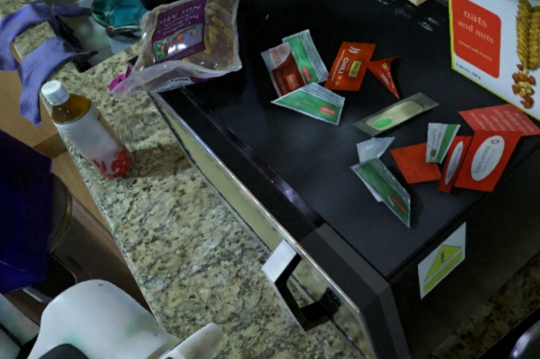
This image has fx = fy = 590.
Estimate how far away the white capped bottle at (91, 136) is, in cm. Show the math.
True size ≈ 6.6 cm
Edges: (76, 149), (108, 123)
Size in pixels = √((108 - 76)² + (149 - 123)²) = 41 px
Distance from the camera = focal length · true size / size in pixels = 590 · 6.6 / 41 = 95.0 cm
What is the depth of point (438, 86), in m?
0.662
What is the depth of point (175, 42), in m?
0.699
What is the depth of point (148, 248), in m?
0.952
